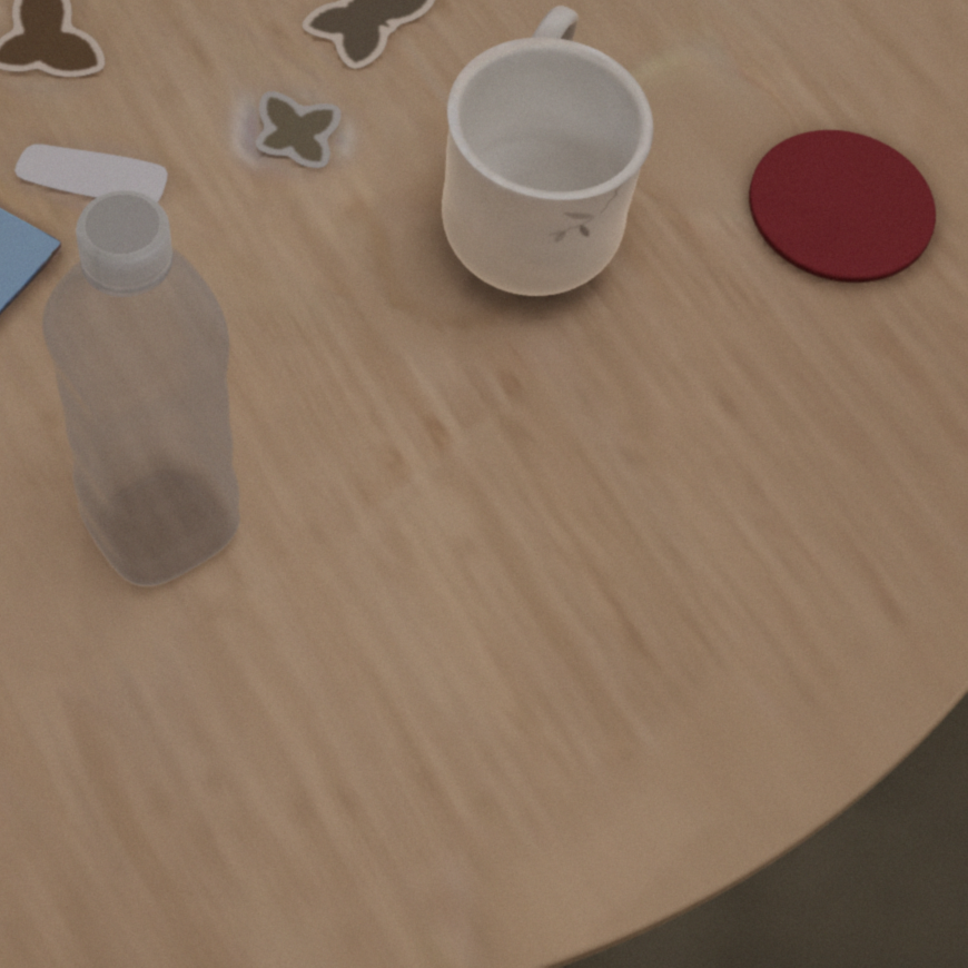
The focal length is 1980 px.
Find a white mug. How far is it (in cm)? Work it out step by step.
Position in the image: (535, 125)
Endpoints: (540, 295), (556, 6)
Size in pixels = sqrt((556 - 540)**2 + (295 - 6)**2) = 289 px
Actual size ~ 13.6 cm
Distance from the camera = focal length * actual size / size in pixels = 1980 * 13.6 / 289 = 93.2 cm
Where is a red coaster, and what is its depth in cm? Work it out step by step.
Position in the image: (869, 188)
Endpoints: (753, 176), (931, 236)
Size in pixels = sqrt((931 - 753)**2 + (236 - 176)**2) = 188 px
Actual size ~ 9.2 cm
Distance from the camera = focal length * actual size / size in pixels = 1980 * 9.2 / 188 = 96.9 cm
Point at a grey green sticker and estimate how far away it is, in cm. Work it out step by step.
Position in the image: (278, 138)
Endpoints: (263, 123), (328, 137)
Size in pixels = sqrt((328 - 263)**2 + (137 - 123)**2) = 66 px
Actual size ~ 3.4 cm
Distance from the camera = focal length * actual size / size in pixels = 1980 * 3.4 / 66 = 102.0 cm
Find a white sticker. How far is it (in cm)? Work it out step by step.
Position in the image: (68, 164)
Endpoints: (18, 161), (164, 186)
Size in pixels = sqrt((164 - 18)**2 + (186 - 161)**2) = 148 px
Actual size ~ 7.5 cm
Distance from the camera = focal length * actual size / size in pixels = 1980 * 7.5 / 148 = 100.3 cm
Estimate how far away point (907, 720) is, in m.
0.850
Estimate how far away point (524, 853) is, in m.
0.812
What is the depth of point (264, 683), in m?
0.846
